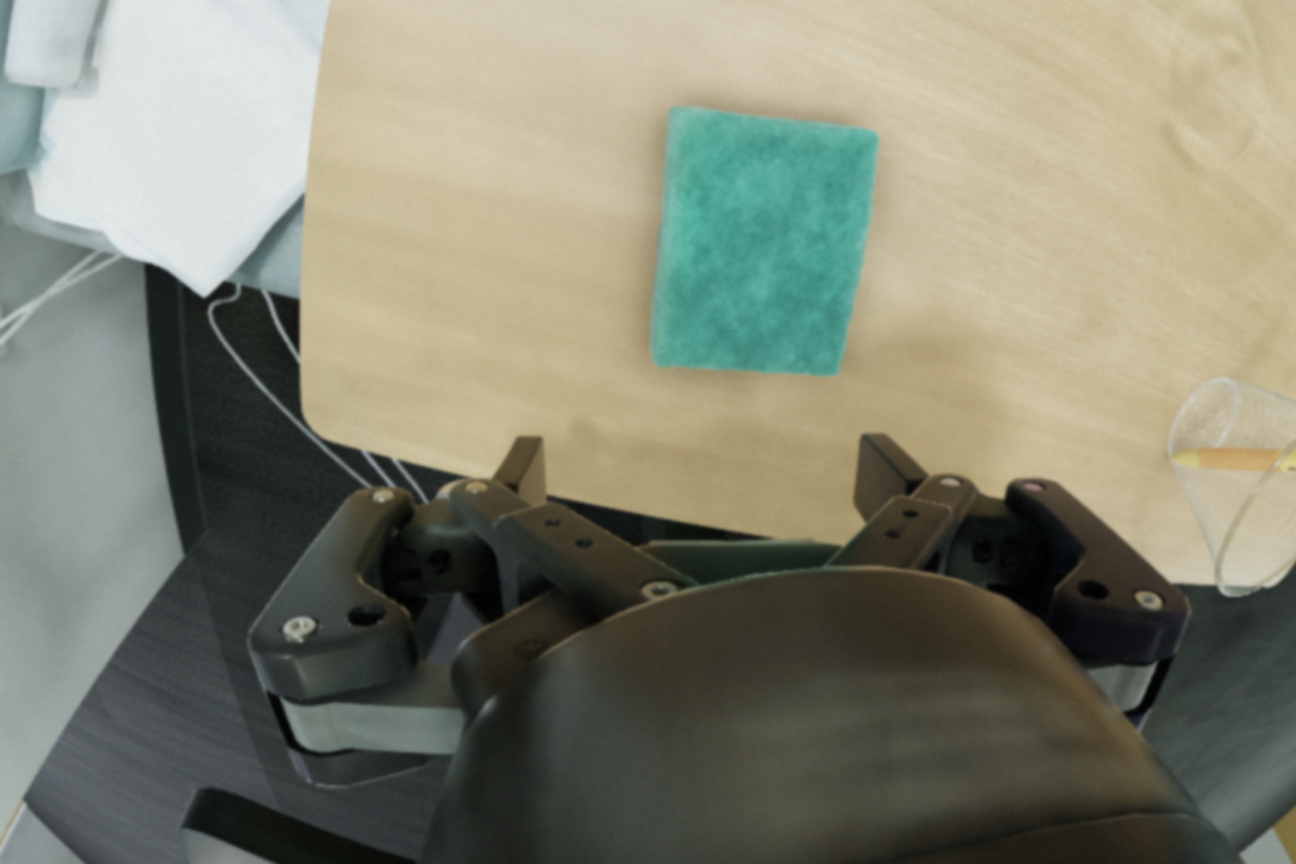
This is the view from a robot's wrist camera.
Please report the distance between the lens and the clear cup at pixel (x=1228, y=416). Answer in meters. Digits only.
0.197
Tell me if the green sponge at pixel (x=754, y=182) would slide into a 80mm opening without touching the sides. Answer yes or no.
Yes.
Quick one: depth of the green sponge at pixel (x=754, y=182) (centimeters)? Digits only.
17.4
